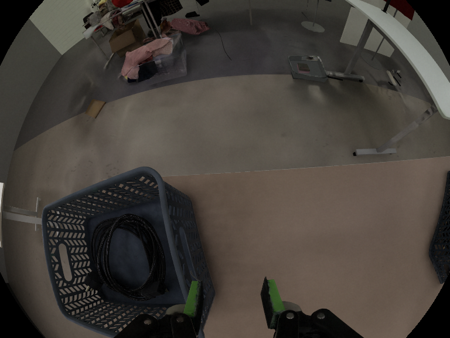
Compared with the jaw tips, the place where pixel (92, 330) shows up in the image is lower.
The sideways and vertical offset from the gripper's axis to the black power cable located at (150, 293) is 12.3 cm to the left and 10.2 cm down.
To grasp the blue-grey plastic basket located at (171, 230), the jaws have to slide left.
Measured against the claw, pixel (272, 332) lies right.
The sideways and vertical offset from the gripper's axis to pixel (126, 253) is 20.3 cm to the left and 7.8 cm down.
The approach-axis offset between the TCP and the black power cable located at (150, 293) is 8.3 cm.
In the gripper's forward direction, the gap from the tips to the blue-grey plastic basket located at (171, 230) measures 3.9 cm.
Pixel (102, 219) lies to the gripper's left.
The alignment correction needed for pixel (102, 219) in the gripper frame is 27.9 cm to the left and 2.2 cm down.
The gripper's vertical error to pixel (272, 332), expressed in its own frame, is 19.9 cm down.
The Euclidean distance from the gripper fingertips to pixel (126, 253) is 26.7 cm.
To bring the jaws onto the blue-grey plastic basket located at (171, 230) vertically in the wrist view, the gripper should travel 3.5 cm up.
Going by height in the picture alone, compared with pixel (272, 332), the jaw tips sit higher.
